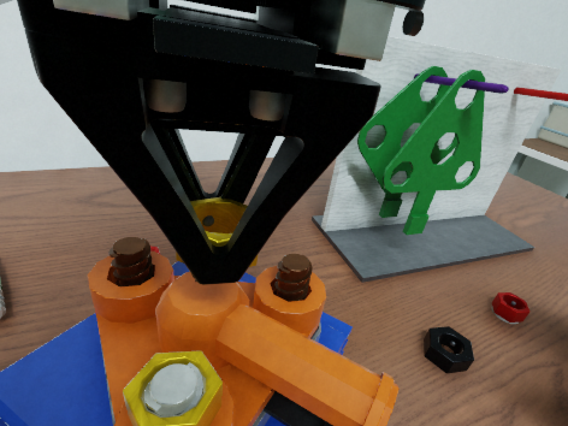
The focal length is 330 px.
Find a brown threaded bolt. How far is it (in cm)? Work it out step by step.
Pixel: (291, 266)
Edge pixels: (275, 274), (310, 281)
Size in the image = sqrt((310 - 275)^2 + (281 - 274)^2) = 36 px
Physical size ≈ 2.0 cm
Distance from the camera = focal length * physical size / size in the image = 330 * 2.0 / 36 = 18.3 cm
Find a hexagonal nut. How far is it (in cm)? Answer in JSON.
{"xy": [206, 409], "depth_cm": 11.6}
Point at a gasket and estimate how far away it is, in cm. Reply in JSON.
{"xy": [469, 137], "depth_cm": 34.3}
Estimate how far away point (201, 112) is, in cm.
7.5
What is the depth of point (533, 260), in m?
0.48
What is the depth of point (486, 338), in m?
0.33
